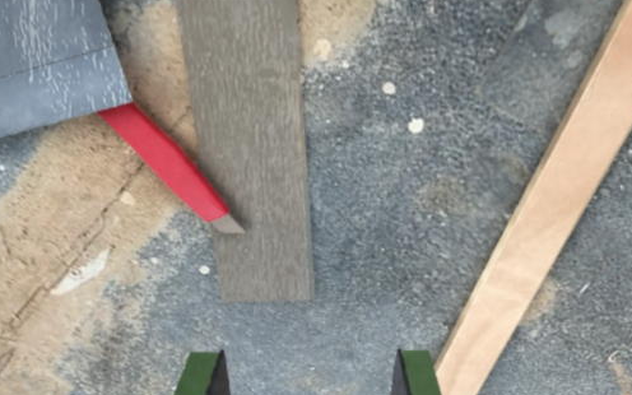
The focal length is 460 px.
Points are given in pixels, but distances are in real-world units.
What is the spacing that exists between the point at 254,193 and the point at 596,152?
21.0 cm

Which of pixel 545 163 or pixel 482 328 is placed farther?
pixel 482 328

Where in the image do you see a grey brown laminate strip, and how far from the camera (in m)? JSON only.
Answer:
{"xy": [259, 55], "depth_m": 0.259}

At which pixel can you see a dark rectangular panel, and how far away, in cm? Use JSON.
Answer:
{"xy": [79, 77], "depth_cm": 24.8}

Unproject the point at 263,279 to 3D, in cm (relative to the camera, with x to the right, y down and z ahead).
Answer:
(-3.6, 5.7, 31.5)

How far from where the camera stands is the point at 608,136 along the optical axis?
0.26 meters

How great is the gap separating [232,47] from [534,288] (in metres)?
0.25

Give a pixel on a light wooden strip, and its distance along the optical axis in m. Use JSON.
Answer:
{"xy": [512, 265], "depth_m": 0.296}

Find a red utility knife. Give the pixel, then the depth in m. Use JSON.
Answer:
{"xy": [139, 122], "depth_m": 0.269}

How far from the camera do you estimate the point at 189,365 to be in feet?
0.37

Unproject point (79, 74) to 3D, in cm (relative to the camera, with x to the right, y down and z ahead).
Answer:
(-12.5, -6.5, 24.7)

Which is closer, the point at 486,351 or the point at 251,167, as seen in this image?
the point at 251,167

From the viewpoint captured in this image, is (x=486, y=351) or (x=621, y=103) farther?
(x=486, y=351)

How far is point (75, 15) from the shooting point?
240 millimetres

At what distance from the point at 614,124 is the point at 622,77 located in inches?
1.06

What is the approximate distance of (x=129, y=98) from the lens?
0.25 m

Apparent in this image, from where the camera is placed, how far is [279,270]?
0.31 m

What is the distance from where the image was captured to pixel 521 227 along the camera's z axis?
0.29 meters

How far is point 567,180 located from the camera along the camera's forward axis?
273 mm

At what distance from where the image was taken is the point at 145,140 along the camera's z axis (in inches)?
10.72

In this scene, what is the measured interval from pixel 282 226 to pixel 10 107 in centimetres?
16.5
